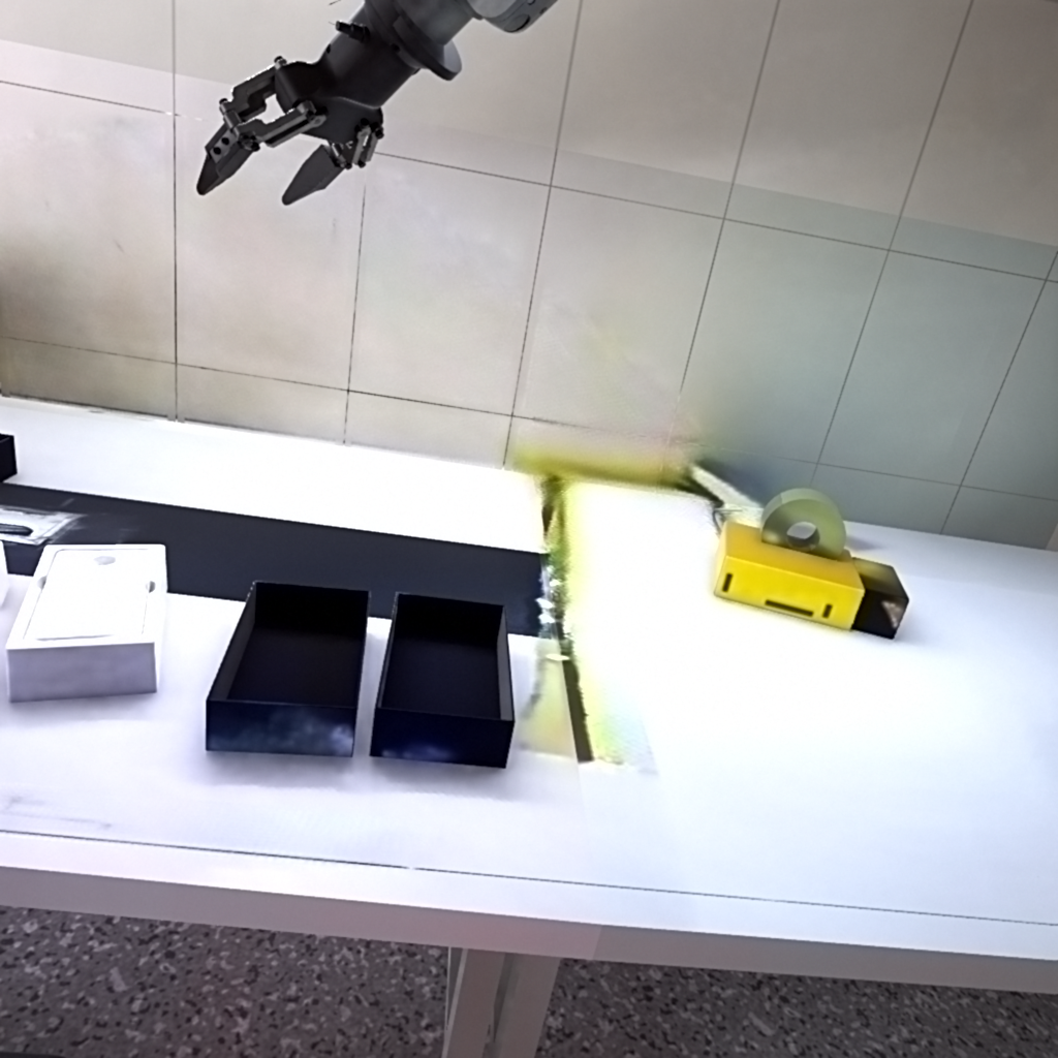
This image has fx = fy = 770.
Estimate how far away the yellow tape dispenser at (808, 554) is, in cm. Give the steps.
Physical size ≈ 21.8 cm
Endpoints: (721, 532), (898, 578)
Apparent size = √((898 - 721)² + (578 - 532)²) = 183 px
Distance = focal length × physical size / apparent size = 770 × 21.8 / 183 = 91.7 cm
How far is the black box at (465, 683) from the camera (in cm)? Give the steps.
Physical size ≈ 10.8 cm
Endpoints: (381, 674), (512, 689)
Apparent size = √((512 - 381)² + (689 - 674)²) = 132 px
Distance = focal length × physical size / apparent size = 770 × 10.8 / 132 = 63.0 cm
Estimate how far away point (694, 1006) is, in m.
1.257
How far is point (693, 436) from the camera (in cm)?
122.5
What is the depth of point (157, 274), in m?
1.091
